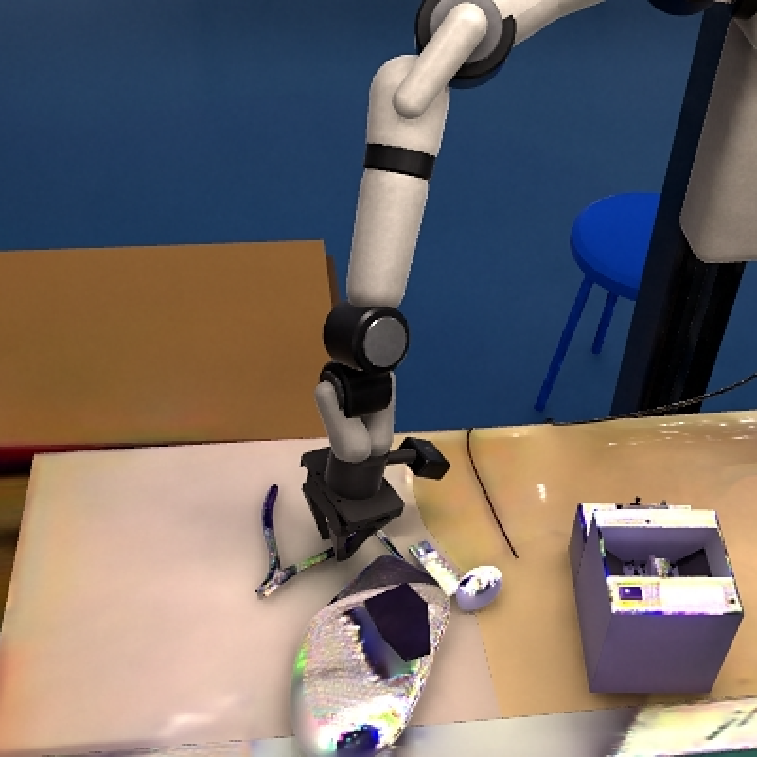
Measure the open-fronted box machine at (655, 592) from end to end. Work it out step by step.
Physical size ~ 17.8 cm
Opposite edges: (652, 505), (660, 692)
Size in the image = sqrt((660 - 652)**2 + (692 - 505)**2) = 187 px
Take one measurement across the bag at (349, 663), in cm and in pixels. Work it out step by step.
Physical size ~ 12.6 cm
Opposite edges: (299, 645), (423, 690)
Size in the image = sqrt((423 - 299)**2 + (690 - 645)**2) = 132 px
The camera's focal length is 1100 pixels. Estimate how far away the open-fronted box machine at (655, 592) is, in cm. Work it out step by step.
Depth = focal length * physical size / size in the image = 1100 * 17.8 / 187 = 104.7 cm
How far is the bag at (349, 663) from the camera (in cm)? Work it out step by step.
Depth = focal length * physical size / size in the image = 1100 * 12.6 / 132 = 105.0 cm
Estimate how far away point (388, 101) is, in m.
0.96
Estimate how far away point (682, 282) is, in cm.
147.2
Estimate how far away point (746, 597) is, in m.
1.14
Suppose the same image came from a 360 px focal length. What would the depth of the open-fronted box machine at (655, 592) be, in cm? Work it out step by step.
Depth = focal length * physical size / size in the image = 360 * 17.8 / 187 = 34.3 cm
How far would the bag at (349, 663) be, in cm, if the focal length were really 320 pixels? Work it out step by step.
Depth = focal length * physical size / size in the image = 320 * 12.6 / 132 = 30.5 cm
